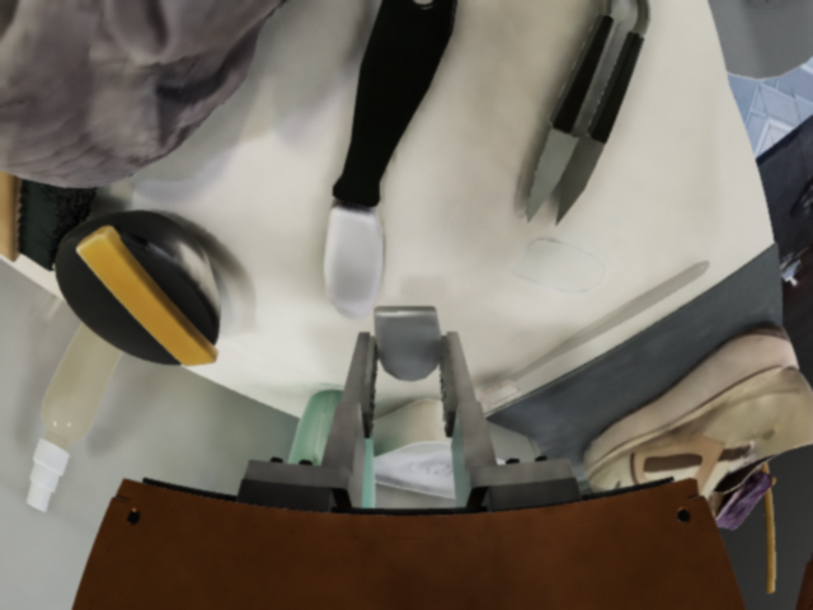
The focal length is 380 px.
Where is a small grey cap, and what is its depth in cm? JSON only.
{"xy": [408, 342], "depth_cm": 14.5}
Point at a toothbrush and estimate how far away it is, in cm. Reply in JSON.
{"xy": [623, 313], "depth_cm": 20.2}
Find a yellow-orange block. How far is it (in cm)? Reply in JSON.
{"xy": [164, 323], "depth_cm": 15.0}
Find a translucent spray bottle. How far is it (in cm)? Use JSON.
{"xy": [87, 361], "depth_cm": 16.9}
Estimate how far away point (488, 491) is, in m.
0.083
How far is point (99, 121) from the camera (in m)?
0.078
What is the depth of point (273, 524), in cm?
7.1
